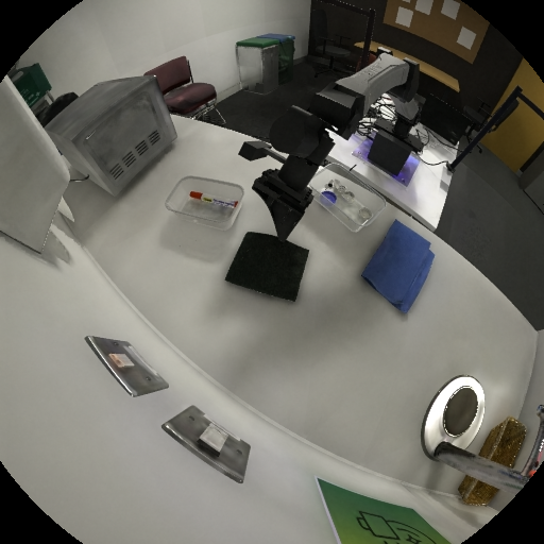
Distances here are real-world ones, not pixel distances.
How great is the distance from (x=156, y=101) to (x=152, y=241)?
1.327 ft

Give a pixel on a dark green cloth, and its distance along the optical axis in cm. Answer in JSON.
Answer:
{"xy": [269, 271], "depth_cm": 44.3}

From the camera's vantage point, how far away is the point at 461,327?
0.403 metres

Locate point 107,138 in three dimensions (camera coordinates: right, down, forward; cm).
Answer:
(-41.2, -33.5, 39.9)

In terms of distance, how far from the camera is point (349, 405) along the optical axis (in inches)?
14.37

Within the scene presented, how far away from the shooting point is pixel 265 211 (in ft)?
1.684

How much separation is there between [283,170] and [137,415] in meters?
0.390

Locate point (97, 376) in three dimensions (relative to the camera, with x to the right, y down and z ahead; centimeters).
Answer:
(-15.1, 9.1, 14.2)

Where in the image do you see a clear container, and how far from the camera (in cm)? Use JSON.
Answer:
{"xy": [378, 206], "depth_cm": 48.1}

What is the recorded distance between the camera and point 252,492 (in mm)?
127

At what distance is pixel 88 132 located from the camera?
34.2 cm

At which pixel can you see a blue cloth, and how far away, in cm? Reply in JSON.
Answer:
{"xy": [388, 275], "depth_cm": 44.4}

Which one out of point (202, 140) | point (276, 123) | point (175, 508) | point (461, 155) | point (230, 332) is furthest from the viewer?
point (461, 155)

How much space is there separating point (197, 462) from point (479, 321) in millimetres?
654

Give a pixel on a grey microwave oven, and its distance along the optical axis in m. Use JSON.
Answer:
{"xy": [116, 133], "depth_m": 0.411}

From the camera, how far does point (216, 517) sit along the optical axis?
7.9 cm

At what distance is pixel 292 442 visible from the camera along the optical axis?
0.309 metres

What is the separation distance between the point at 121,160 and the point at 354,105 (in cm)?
58.0

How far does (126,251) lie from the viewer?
48.8cm

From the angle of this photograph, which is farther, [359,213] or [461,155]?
[461,155]

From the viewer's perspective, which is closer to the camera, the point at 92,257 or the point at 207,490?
the point at 207,490
